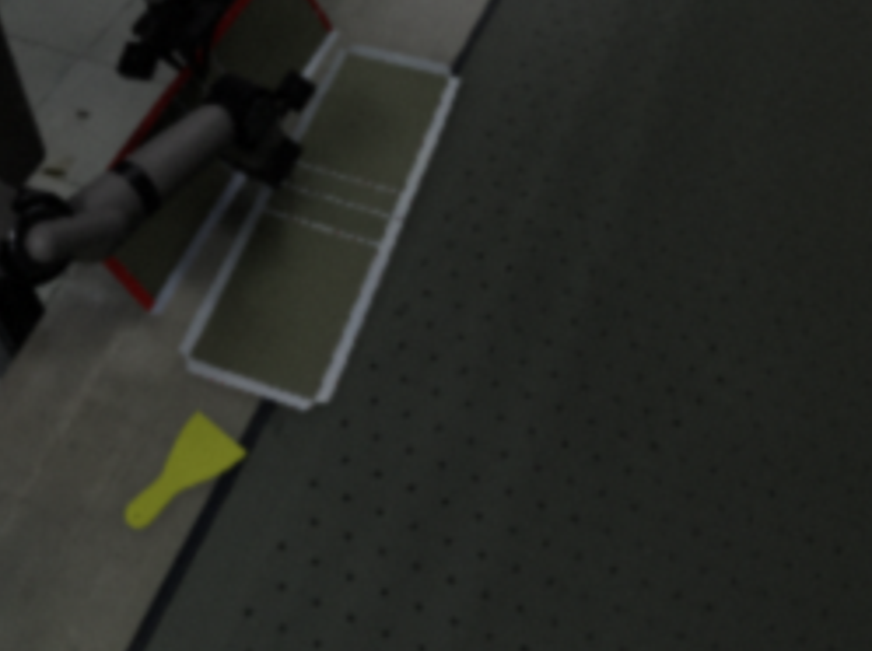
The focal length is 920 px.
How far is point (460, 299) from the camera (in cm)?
113.2
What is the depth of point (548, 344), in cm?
110.3
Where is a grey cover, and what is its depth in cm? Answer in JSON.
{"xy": [351, 222], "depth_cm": 117.9}
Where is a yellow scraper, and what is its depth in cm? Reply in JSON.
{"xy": [218, 453], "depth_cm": 101.3}
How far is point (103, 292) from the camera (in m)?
1.121
